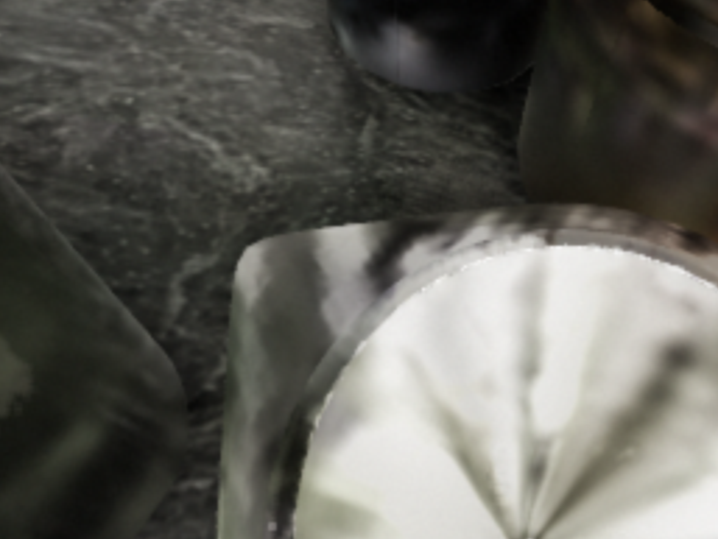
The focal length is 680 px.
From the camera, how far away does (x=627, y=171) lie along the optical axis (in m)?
0.165

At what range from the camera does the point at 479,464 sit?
15.0 centimetres

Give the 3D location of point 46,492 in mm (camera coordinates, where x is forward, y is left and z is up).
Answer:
(140, 53, -41)

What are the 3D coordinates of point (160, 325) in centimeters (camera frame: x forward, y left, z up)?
(21.2, 5.2, -1.6)

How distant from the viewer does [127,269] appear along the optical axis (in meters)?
0.222

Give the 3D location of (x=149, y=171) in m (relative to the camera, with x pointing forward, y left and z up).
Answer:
(0.239, 0.061, 0.031)

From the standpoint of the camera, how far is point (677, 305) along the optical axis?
121 mm

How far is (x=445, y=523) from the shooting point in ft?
0.472

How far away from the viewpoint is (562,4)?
16.3cm

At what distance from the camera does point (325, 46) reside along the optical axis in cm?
26.3

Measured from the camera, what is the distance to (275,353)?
11.6cm

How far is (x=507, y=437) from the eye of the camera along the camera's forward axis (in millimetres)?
149
